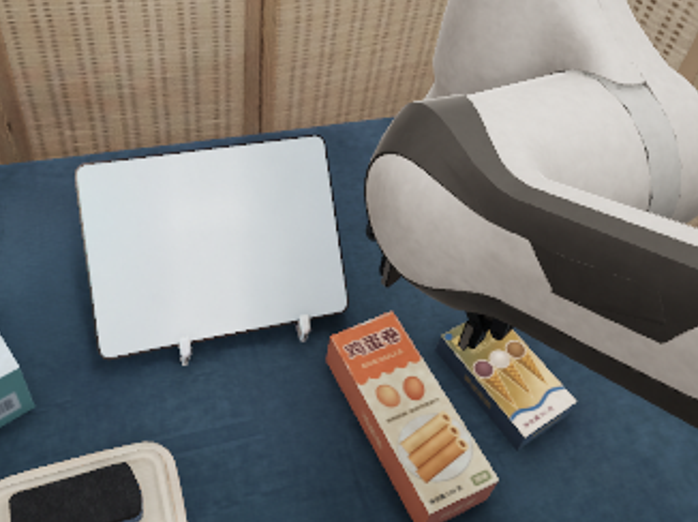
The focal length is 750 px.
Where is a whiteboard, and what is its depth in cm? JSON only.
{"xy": [223, 247], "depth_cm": 88.5}
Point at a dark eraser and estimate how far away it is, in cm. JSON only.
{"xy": [114, 508], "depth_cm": 69.2}
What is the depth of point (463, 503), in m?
0.77
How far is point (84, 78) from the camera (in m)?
1.43
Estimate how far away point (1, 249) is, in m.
0.96
